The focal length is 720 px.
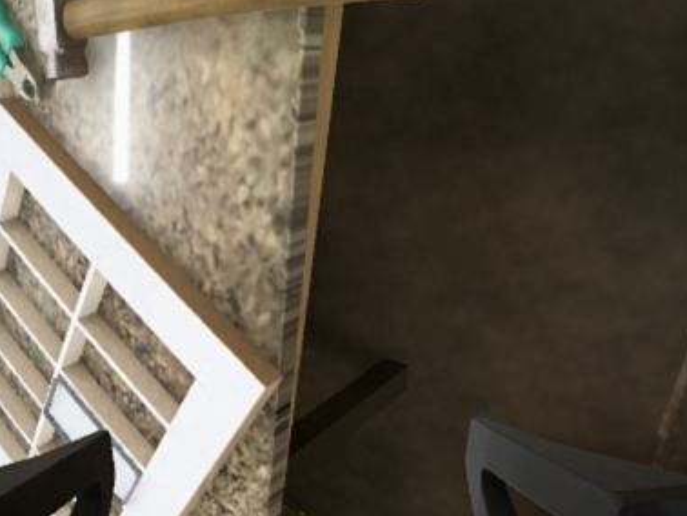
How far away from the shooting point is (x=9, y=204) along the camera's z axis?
513 mm

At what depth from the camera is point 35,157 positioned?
468 millimetres

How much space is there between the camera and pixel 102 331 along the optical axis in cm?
49.1

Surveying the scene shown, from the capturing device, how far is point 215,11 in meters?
0.35

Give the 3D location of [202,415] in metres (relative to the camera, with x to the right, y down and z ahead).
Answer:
(-0.088, 0.098, 0.438)

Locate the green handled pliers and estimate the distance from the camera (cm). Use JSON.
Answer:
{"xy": [8, 64], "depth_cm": 47.4}

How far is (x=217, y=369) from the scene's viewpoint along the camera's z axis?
420 mm

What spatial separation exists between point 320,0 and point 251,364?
206mm

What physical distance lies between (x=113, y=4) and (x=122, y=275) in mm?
170

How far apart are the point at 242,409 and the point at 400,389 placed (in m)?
1.16

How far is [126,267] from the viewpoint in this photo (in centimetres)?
44.2

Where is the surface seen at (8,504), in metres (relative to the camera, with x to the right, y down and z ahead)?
(-0.055, 0.040, 0.104)

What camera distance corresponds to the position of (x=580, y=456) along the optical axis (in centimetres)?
12.4

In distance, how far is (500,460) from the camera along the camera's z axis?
0.15 metres
